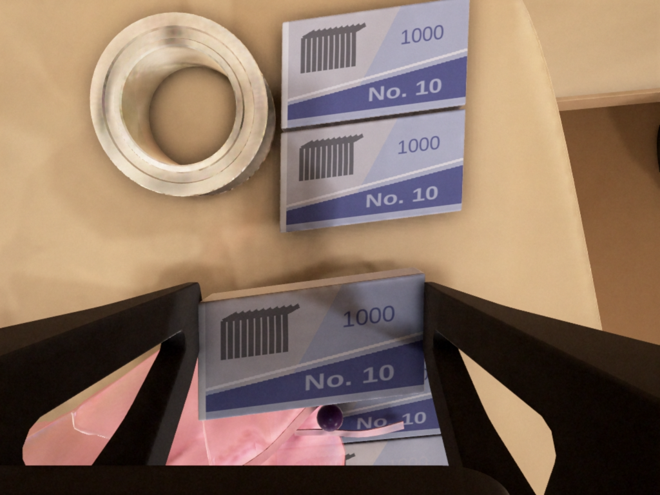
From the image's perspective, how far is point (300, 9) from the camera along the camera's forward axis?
0.449 feet

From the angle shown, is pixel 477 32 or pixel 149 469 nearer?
pixel 149 469

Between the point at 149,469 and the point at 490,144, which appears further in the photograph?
the point at 490,144

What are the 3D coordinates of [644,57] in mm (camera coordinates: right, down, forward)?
(415, -251, 530)

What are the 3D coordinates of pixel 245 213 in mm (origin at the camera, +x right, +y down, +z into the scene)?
(-30, -12, 146)

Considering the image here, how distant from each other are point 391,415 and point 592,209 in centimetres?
93.6

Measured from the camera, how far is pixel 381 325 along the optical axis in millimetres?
106

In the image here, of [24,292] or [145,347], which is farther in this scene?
[24,292]

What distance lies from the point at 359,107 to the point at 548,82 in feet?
0.227

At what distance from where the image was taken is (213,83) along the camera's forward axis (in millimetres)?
140

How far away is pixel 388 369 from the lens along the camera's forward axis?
0.107 metres

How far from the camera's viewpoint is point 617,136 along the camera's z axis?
0.862 meters

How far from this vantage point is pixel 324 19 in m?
0.124

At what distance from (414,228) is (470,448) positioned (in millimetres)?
81

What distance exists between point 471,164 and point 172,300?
0.109 meters

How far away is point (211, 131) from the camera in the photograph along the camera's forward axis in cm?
14.2

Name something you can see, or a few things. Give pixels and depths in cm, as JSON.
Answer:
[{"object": "staple box", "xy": [276, 347], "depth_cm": 10.6}]

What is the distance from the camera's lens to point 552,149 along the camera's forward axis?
0.143m
